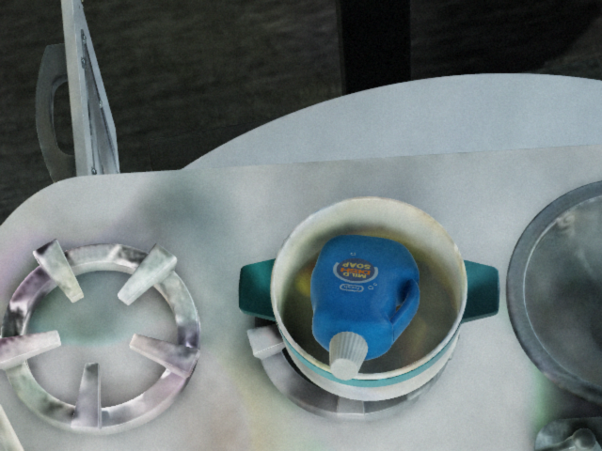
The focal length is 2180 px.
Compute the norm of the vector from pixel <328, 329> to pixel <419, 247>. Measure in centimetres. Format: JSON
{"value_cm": 11}
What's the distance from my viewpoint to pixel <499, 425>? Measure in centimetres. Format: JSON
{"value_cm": 142}
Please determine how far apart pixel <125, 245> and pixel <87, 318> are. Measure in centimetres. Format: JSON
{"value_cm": 6}
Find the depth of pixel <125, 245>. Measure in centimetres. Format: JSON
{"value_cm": 147}
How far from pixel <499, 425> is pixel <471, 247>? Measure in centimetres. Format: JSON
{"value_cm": 13}
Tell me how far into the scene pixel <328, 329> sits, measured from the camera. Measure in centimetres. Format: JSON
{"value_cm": 135}
